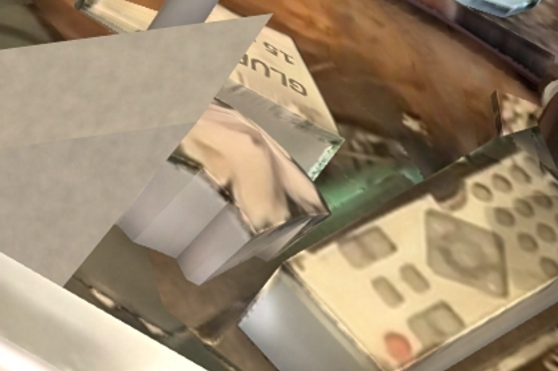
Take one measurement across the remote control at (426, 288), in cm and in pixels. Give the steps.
True size ~ 4.7 cm
Endpoints: (377, 207), (467, 356)
Apparent size = sqrt((467 - 377)**2 + (356 - 207)**2) = 174 px
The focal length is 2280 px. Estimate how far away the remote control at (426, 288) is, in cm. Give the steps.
Distance = focal length * true size / apparent size = 2280 * 4.7 / 174 = 61.6 cm
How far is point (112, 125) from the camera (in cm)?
39.2
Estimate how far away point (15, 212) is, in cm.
39.6
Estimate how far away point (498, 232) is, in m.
0.616
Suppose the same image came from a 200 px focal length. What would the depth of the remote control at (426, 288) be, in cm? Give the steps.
Distance = focal length * true size / apparent size = 200 * 4.7 / 174 = 5.4 cm
